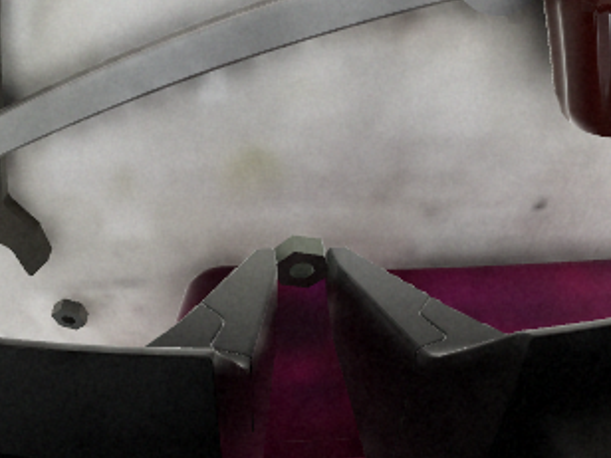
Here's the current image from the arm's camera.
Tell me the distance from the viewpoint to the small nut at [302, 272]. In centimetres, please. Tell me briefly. In camera coordinates, the small nut at [302, 272] has a depth of 11.2 cm.
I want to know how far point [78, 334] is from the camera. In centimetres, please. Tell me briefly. Point [78, 334] appears at a camera distance of 17.7 cm.
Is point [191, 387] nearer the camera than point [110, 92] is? yes
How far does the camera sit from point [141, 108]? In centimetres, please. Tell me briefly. Seen from the camera, point [141, 108] lies at a depth of 10.8 cm.
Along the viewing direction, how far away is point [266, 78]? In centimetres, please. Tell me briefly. Point [266, 78] has a depth from the camera of 10.6 cm.
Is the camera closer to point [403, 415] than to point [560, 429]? no
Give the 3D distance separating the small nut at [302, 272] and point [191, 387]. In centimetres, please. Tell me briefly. Taking depth into account, the small nut at [302, 272] and point [191, 387] are 7.5 cm apart.
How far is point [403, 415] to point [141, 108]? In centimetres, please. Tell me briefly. The 3D distance between point [403, 415] and point [141, 108] comes to 8.7 cm.
